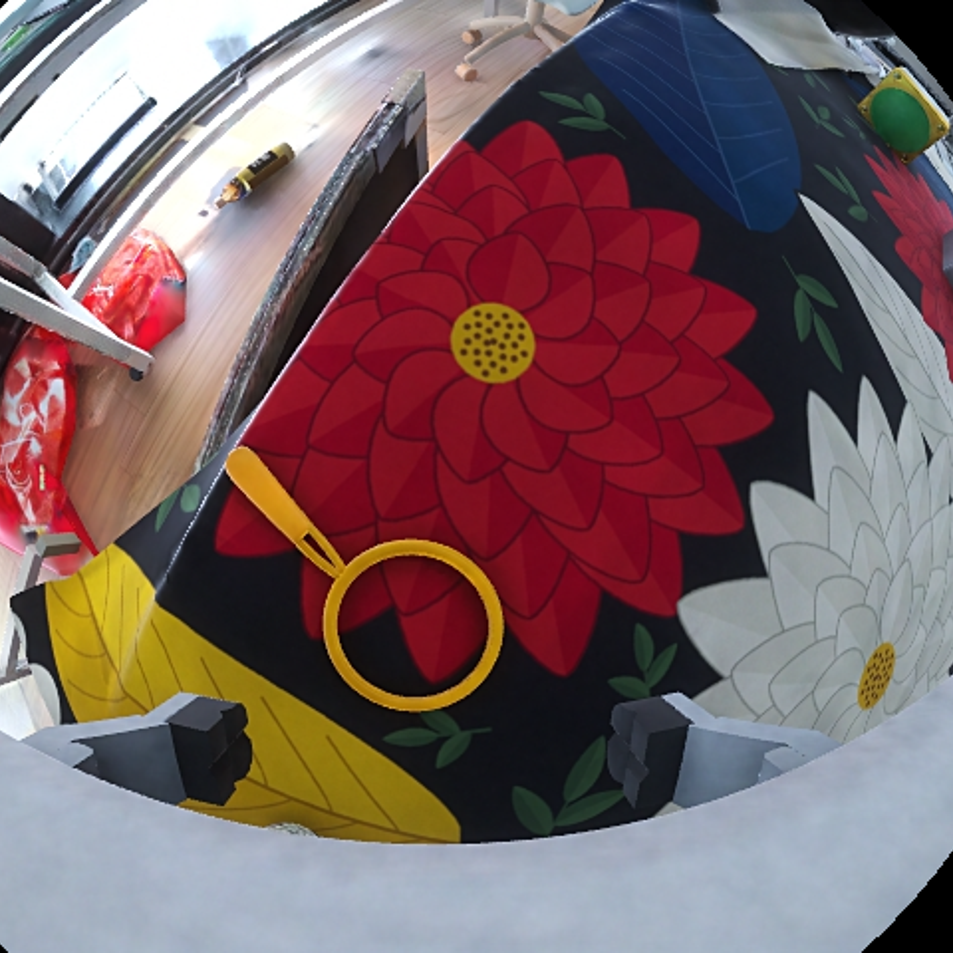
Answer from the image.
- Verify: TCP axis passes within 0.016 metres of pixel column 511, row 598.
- No
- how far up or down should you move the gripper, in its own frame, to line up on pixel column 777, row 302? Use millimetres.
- The gripper should go 136 millimetres up.
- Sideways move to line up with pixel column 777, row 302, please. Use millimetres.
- For pixel column 777, row 302: 154 millimetres right.
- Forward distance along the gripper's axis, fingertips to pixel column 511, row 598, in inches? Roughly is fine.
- Close to 2 inches.
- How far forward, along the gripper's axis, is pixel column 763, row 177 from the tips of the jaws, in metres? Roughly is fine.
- 0.06 metres.
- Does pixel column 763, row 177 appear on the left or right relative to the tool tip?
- Pretty sure it's right.
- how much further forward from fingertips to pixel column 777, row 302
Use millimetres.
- About 56 millimetres along the axis.
